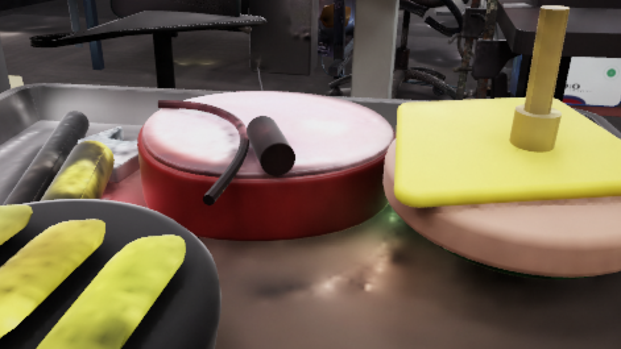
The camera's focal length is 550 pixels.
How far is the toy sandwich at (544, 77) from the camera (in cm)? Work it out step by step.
True span ≈ 4.5 cm
Endpoints: (530, 151), (559, 5)
Span in the image = √((559 - 530)² + (151 - 5)²) = 149 px
Distance = focal length × true span / span in the image = 550 × 4.5 / 149 = 16.6 cm
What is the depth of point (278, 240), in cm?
20.9
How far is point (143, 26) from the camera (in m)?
1.494
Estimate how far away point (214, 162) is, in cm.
20.6
